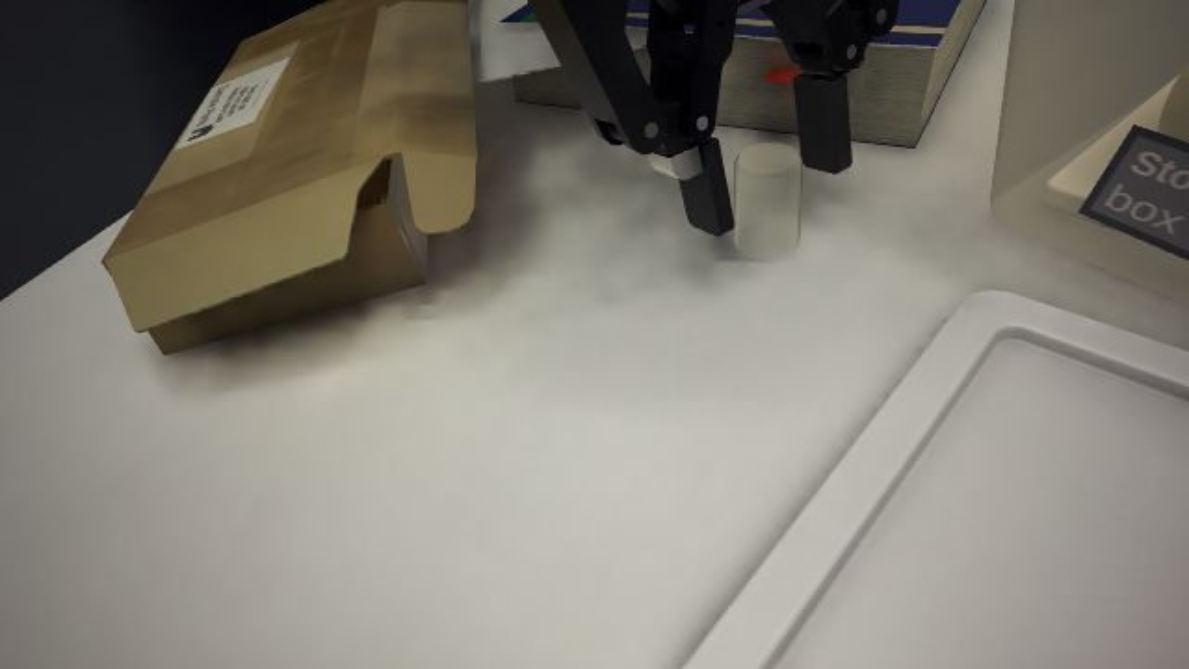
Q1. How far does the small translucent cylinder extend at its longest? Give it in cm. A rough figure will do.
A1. 5 centimetres

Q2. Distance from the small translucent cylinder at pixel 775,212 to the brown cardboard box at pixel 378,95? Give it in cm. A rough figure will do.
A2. 18 centimetres

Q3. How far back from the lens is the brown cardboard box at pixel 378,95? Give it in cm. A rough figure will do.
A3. 29 centimetres

